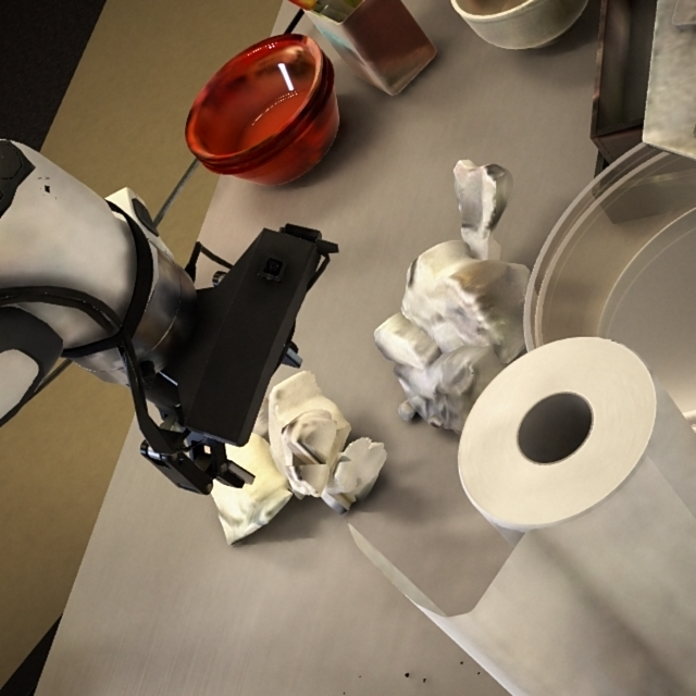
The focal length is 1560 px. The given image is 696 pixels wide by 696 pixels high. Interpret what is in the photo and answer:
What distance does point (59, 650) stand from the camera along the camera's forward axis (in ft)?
4.25

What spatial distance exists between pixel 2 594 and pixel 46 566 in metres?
0.10

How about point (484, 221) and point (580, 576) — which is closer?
point (580, 576)

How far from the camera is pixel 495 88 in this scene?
140.6 cm

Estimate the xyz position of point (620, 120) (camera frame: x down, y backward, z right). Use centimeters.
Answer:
(-17.9, -122.3, 21.4)

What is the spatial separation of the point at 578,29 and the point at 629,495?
75.6 cm

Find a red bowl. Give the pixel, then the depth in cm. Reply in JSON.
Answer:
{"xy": [260, 78], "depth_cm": 154.4}

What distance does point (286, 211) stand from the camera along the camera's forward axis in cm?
147.4

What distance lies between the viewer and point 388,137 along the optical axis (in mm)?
1453

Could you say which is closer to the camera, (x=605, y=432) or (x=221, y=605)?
(x=605, y=432)

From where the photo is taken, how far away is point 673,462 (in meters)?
0.74

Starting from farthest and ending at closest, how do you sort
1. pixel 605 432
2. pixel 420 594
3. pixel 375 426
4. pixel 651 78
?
pixel 375 426, pixel 651 78, pixel 420 594, pixel 605 432

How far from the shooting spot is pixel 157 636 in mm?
1242

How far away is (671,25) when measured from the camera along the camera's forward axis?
116.4 cm

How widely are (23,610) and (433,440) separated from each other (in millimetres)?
1810

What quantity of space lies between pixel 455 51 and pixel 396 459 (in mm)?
456

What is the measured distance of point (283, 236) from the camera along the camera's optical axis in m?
0.95

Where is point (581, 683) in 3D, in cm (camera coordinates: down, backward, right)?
(17.3, -80.1, 12.0)
